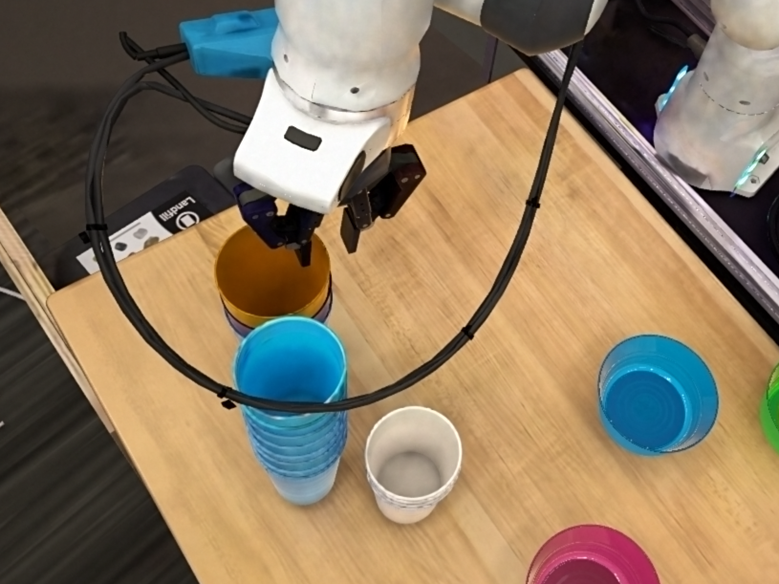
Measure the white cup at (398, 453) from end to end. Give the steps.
Real size ≈ 7.9 cm
Endpoints: (364, 453), (462, 453)
Size in the image = 462 − 364 = 98 px
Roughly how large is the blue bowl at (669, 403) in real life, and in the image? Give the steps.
Real size ≈ 12.1 cm
Endpoints: (658, 334), (658, 455)
Size in the image = 455 − 334 = 121 px
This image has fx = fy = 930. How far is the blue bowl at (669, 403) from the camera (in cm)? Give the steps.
Depth = focal length × real size ÷ size in the image = 930 × 12.1 ÷ 121 = 93.0 cm
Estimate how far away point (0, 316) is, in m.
1.84
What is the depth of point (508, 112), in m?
1.11
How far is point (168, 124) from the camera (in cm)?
214.0
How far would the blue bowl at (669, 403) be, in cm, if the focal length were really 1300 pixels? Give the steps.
Depth = focal length × real size ÷ size in the image = 1300 × 12.1 ÷ 121 = 130.0 cm
